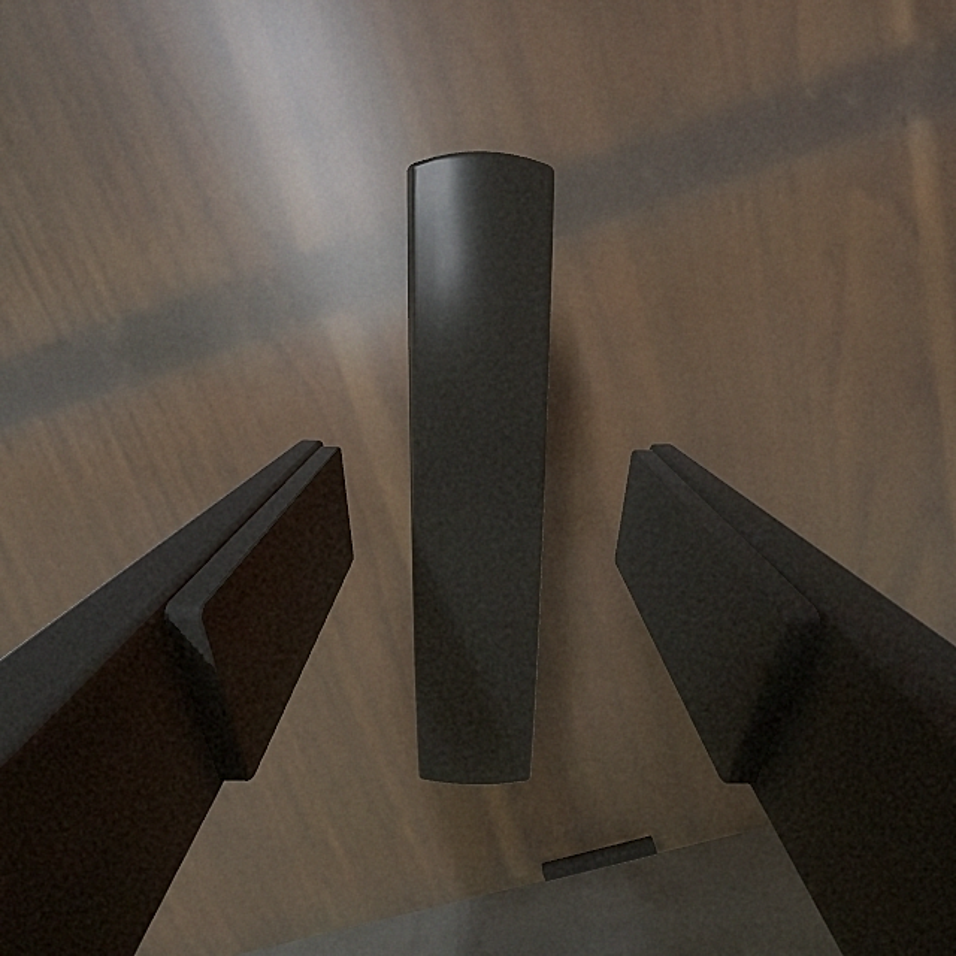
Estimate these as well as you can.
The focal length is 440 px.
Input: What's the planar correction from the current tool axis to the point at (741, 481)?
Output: You'd move 8.3 cm to the right and 2.2 cm down.
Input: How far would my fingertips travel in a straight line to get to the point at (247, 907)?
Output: Distance is 20.6 cm.
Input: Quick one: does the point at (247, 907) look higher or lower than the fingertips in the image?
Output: The point at (247, 907) is lower in the image.
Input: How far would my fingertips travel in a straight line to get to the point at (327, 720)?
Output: Distance is 12.5 cm.
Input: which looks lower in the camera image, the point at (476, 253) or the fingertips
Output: The fingertips are lower in the camera image.
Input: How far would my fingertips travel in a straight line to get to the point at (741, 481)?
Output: Distance is 10.4 cm.
